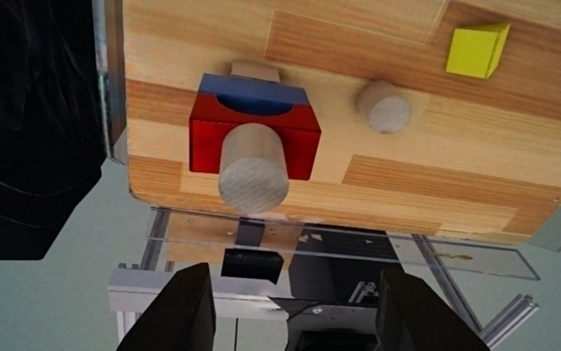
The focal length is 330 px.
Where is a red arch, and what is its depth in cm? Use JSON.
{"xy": [298, 156], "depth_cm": 16.1}
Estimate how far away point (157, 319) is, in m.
0.08
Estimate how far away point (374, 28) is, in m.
0.21
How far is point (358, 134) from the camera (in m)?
0.26
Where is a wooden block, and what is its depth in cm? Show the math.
Location: (269, 75)
Edges: (231, 67), (278, 75)
Apparent size = √((278 − 231)² + (75 − 67)²) = 48 px
Actual size ≈ 2.9 cm
Depth = focal length × actual size ÷ apparent size = 330 × 2.9 ÷ 48 = 19.9 cm
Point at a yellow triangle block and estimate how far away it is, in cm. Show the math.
Location: (472, 58)
Edges: (451, 41), (500, 52)
Apparent size = √((500 − 451)² + (52 − 41)²) = 50 px
Actual size ≈ 3.3 cm
Depth = focal length × actual size ÷ apparent size = 330 × 3.3 ÷ 50 = 21.8 cm
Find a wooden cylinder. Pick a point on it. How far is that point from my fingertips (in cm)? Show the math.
Where the fingertips would meet: at (298, 294), depth ≈ 11.0 cm
Wooden cylinder: at (248, 144), depth ≈ 13.2 cm
Forward = object depth − fingertip depth = 13.2 − 11.0 = 2.2 cm
Right of the fingertips ≈ -1.9 cm
Down from the fingertips ≈ -5.2 cm
Total distance = √(forward² + right² + down²) = √(2.2² + (-1.9)² + (-5.2)²) = 6.0 cm
